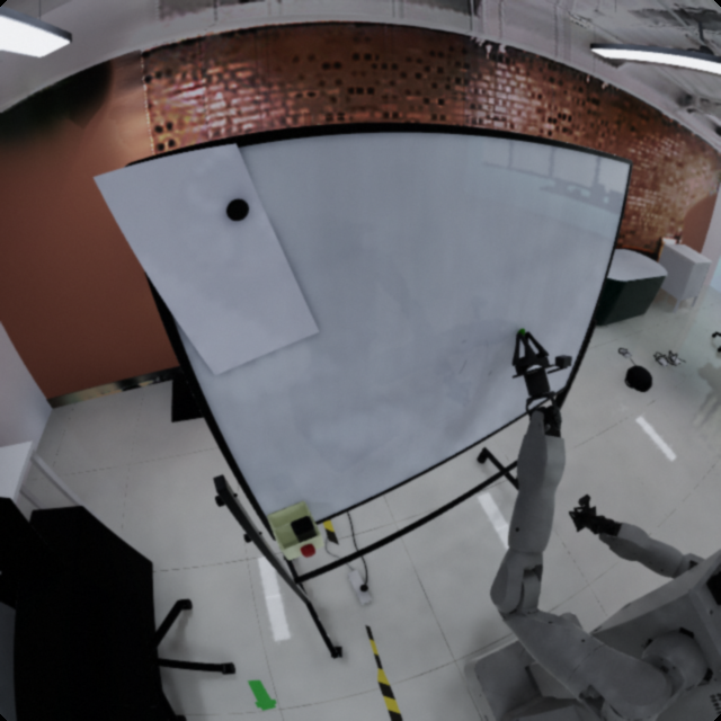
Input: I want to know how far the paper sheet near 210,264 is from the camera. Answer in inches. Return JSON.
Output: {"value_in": 15.3}
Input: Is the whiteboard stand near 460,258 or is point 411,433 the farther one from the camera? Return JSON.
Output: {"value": "point 411,433"}
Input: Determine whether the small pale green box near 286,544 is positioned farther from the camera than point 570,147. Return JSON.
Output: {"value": true}
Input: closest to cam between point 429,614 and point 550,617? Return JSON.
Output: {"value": "point 550,617"}
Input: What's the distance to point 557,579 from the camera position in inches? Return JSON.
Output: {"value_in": 52.3}
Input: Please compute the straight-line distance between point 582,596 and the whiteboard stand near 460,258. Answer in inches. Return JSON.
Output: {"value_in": 70.6}
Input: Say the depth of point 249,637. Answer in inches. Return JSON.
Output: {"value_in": 47.3}
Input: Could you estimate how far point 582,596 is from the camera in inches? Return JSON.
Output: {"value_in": 48.1}
